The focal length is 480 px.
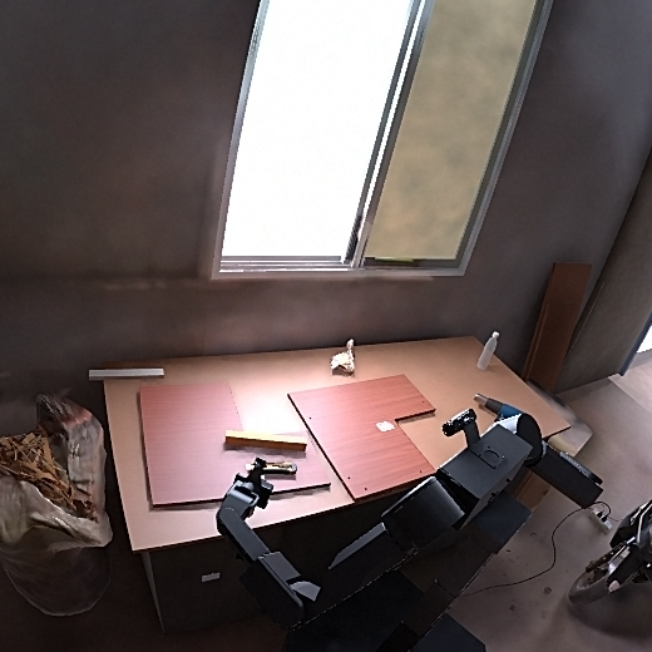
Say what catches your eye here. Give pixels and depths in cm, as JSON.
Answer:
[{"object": "light wood block", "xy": [287, 440], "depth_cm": 149.9}]

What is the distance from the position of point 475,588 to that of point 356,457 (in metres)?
1.133

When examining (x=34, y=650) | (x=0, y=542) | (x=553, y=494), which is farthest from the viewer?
(x=553, y=494)

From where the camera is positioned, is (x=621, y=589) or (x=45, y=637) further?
(x=621, y=589)

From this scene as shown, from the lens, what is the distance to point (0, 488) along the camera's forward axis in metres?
1.103

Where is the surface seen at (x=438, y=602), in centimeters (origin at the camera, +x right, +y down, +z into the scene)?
(29.0, 75.5, 112.3)

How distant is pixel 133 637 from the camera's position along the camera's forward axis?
4.919 feet

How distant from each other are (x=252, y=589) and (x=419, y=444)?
0.921 meters

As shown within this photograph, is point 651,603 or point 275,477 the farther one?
point 651,603

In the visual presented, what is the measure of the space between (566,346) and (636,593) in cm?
169.0

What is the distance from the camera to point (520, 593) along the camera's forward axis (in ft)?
6.520

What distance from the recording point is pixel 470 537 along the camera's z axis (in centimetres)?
99.9

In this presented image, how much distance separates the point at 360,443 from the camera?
5.288ft

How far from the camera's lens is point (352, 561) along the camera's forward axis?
89.1 centimetres

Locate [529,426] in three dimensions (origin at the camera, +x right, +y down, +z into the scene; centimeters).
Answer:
(52.3, 26.7, 114.0)

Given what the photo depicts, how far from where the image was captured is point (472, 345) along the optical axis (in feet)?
7.872

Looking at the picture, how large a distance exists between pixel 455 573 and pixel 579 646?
1451 millimetres

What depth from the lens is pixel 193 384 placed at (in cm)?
168.1
